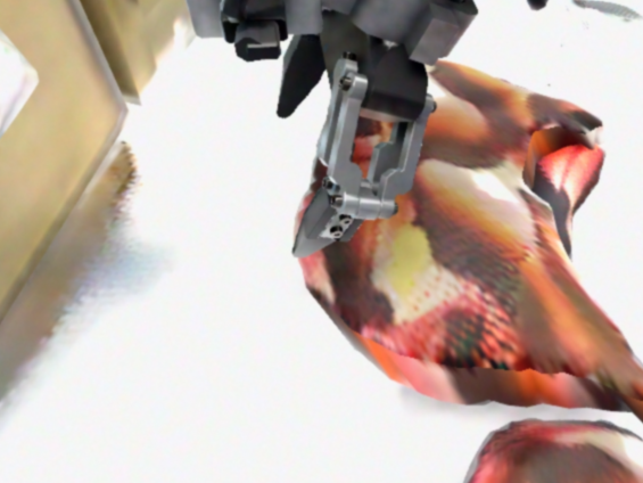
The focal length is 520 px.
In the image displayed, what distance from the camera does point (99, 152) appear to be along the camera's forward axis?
0.455 meters

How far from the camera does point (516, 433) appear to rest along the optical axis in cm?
29.3

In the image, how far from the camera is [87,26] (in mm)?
404

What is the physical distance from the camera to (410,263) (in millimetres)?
309

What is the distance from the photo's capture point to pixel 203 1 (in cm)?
17.6

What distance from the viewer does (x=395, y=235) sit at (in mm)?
316

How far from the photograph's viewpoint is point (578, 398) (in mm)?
306

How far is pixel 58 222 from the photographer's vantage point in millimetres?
426

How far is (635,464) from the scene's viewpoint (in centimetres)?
27.4
